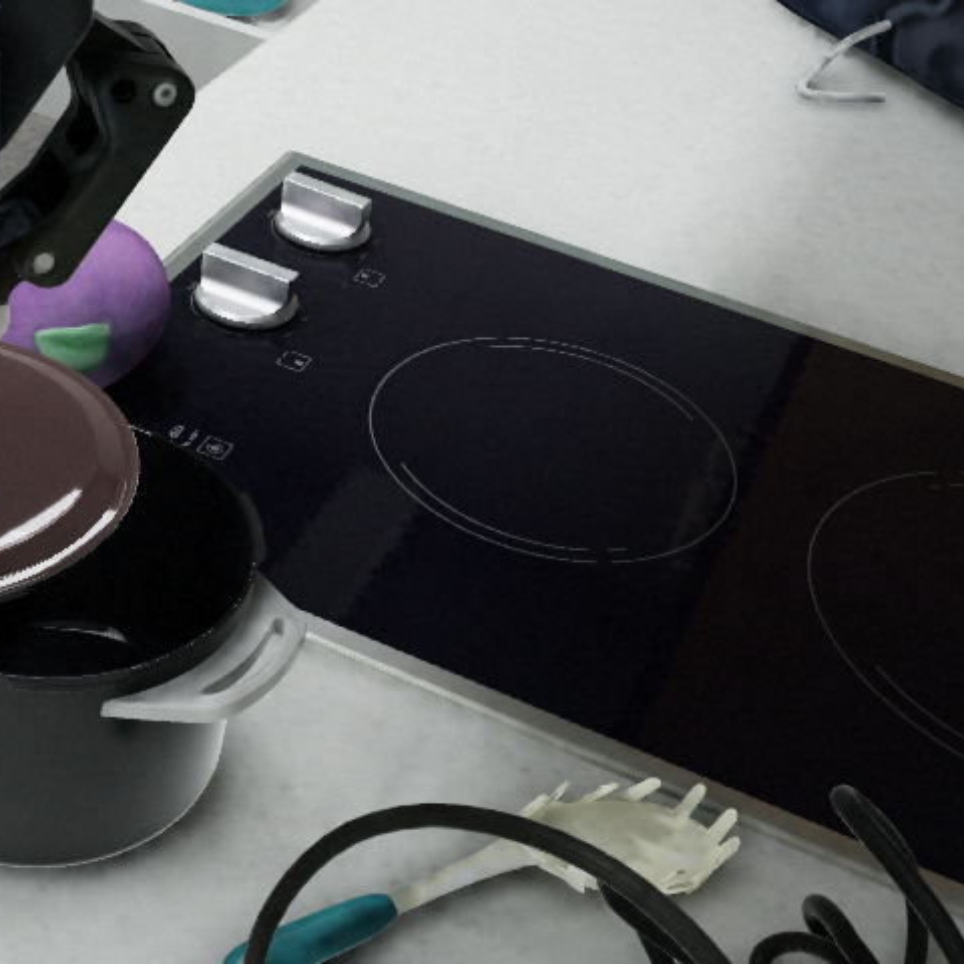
Question: Does the hob knob seen at (326,211) fit in 23 mm of space side to side?
A: Yes
B: No
Answer: B: No

Question: How far is the hob knob seen at (326,211) away from the pasta server seen at (671,860)?
A: 353 mm
B: 162 mm
Answer: A: 353 mm

Question: closest to cam between the hob knob seen at (326,211) and the pasta server seen at (671,860)?
A: the hob knob
B: the pasta server
Answer: B: the pasta server

